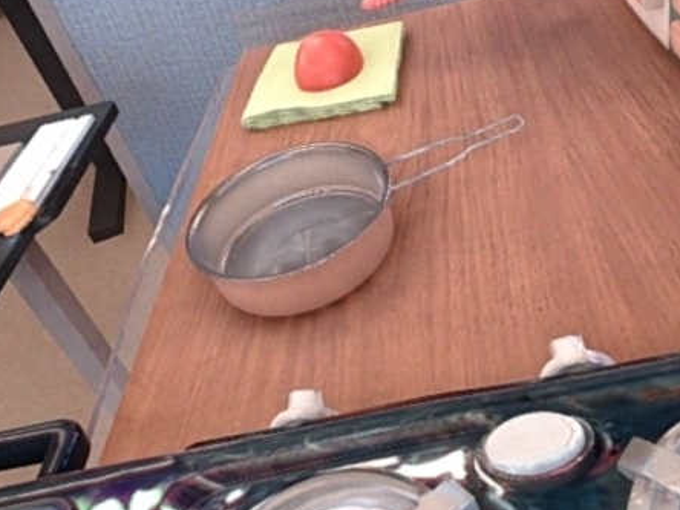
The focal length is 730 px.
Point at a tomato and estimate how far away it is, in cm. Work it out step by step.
Pixel: (333, 57)
Opposite edges: (294, 61), (364, 61)
Apparent size = 364 - 294 = 70 px
Real size ≈ 4.7 cm
Depth = focal length · real size / apparent size = 730 · 4.7 / 70 = 49.0 cm
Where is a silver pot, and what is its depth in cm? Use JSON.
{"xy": [319, 238], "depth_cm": 36.0}
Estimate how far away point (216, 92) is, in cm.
50.9
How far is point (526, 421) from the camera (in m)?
0.199
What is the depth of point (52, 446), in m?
0.239
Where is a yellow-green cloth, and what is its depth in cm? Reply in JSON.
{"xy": [284, 104], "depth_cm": 46.5}
